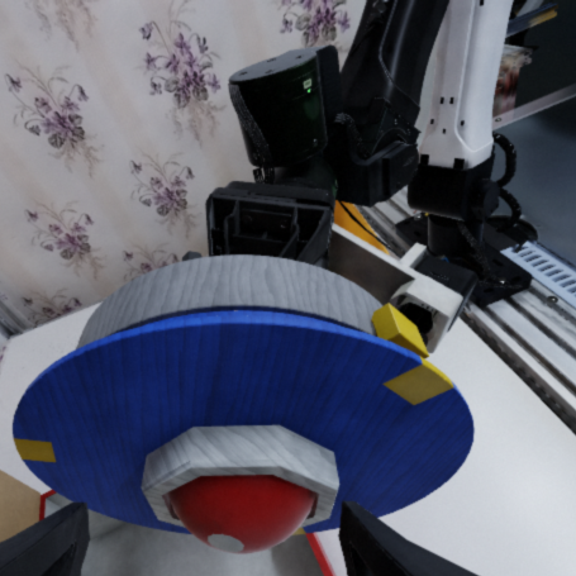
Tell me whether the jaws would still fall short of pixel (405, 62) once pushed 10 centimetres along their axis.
Yes
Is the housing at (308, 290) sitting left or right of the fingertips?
Right
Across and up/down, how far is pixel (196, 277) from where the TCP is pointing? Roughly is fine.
Left: 1 centimetre and up: 8 centimetres
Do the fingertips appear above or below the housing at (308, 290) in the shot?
Below
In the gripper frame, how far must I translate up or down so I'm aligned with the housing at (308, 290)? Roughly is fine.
Up: 8 centimetres
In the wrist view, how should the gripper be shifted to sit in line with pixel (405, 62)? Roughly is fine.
Right: 14 centimetres and up: 22 centimetres
